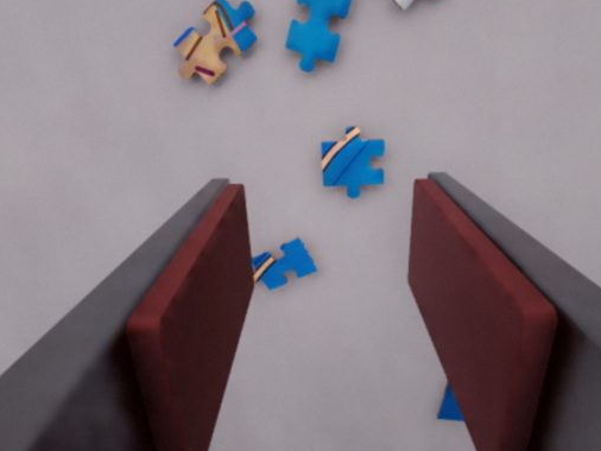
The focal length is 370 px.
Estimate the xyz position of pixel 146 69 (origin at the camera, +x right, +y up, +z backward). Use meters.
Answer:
(-0.047, 0.048, -0.114)

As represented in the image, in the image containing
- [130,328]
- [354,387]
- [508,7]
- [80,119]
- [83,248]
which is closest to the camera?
[130,328]

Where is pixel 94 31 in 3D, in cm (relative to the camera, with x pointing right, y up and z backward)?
(-6.0, 5.7, -11.0)

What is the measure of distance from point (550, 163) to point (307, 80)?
0.084 m

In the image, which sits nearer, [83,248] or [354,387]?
[83,248]

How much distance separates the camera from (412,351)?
0.154 meters

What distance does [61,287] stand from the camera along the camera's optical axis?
150 millimetres

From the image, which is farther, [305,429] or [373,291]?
[305,429]

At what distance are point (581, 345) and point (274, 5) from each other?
10.8 centimetres

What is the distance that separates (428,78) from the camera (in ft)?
0.358

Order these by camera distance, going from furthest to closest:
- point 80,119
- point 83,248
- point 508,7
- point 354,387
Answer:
point 354,387 > point 83,248 > point 80,119 > point 508,7

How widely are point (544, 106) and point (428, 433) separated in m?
0.147

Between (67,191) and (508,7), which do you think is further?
(67,191)

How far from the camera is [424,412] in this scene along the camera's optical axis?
168 mm

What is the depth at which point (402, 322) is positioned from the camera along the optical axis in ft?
0.486

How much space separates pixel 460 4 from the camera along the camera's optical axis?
10.0 centimetres

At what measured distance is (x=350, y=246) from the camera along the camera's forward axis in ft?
0.443

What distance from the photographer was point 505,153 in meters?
0.117

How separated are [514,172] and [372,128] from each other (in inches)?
1.98

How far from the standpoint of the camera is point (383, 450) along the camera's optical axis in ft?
0.589

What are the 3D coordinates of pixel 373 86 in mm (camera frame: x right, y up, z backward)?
(23, 43, -111)

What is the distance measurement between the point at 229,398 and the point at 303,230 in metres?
0.088

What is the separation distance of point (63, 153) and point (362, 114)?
0.099 meters
